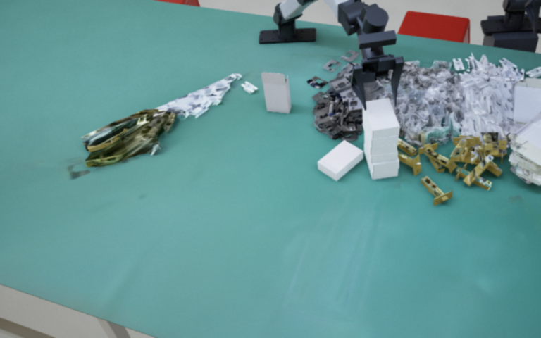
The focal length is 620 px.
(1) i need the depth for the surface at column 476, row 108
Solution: The distance from the camera to the surface at column 476, row 108 is 5.9 ft.
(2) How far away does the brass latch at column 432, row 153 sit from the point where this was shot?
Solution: Measured from the camera, the brass latch at column 432, row 153 is 5.5 ft away.
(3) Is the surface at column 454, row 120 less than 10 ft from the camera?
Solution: yes
